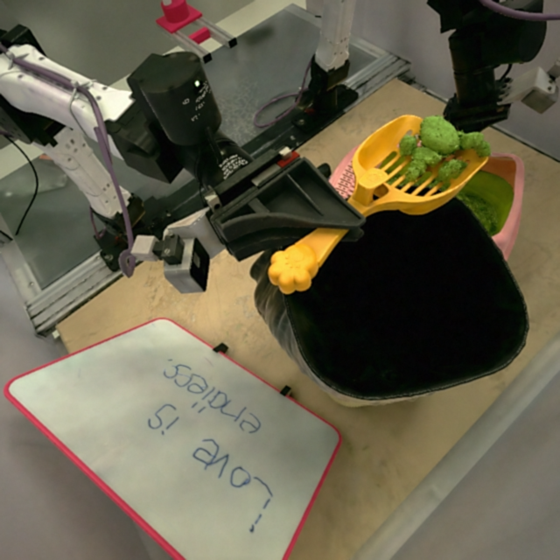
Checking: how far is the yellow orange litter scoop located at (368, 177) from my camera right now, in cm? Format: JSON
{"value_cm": 29.4}
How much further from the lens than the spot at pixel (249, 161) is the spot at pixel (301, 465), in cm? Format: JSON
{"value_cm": 16.9}
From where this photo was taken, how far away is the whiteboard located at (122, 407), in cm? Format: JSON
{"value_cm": 48.2}
